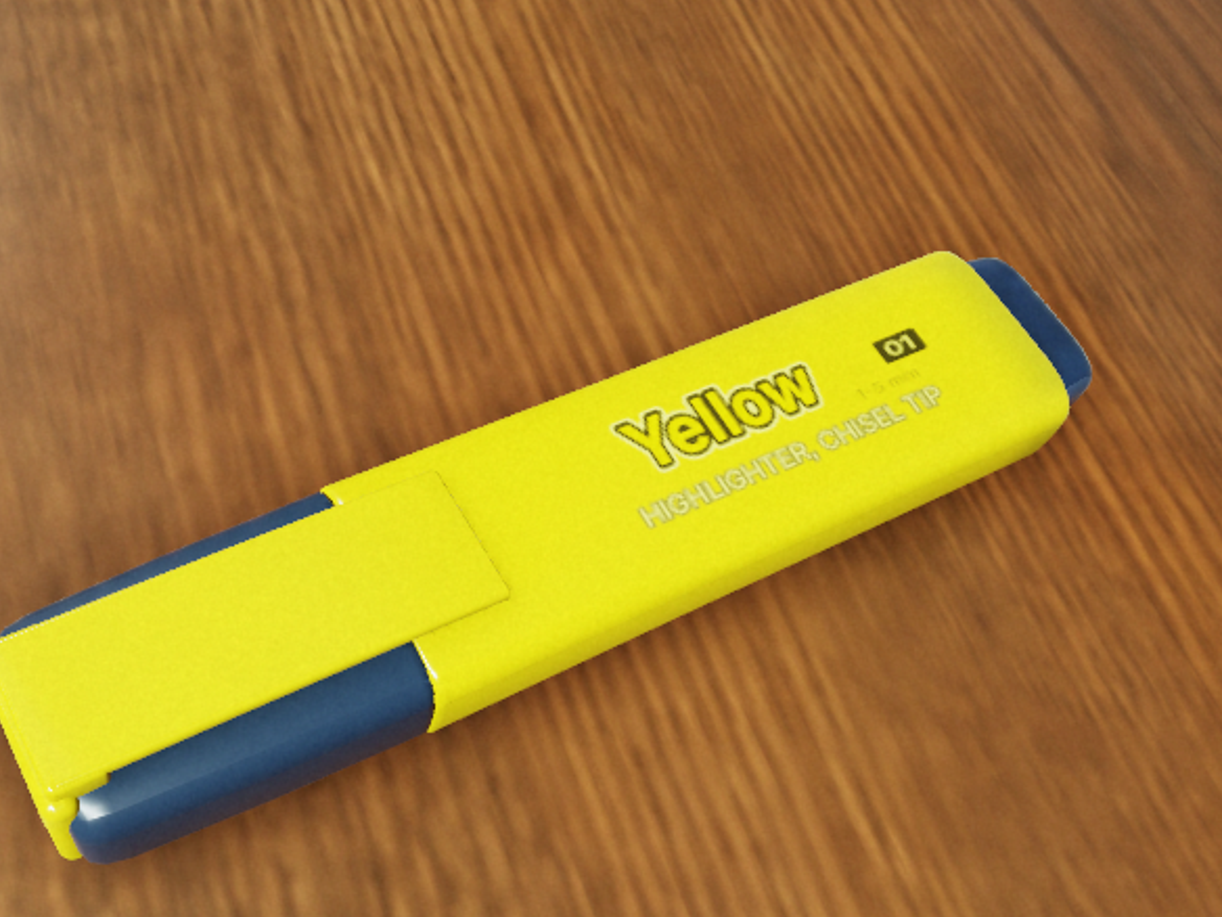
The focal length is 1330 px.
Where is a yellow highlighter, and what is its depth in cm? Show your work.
Location: (641, 551)
Opposite edges: (673, 354), (770, 573)
Apparent size = √((770 − 673)² + (573 − 354)²) = 240 px
Actual size ≈ 2.4 cm
Distance = focal length × actual size ÷ apparent size = 1330 × 2.4 ÷ 240 = 13.3 cm
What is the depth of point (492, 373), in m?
0.145
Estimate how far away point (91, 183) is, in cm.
15.1
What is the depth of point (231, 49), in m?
0.163
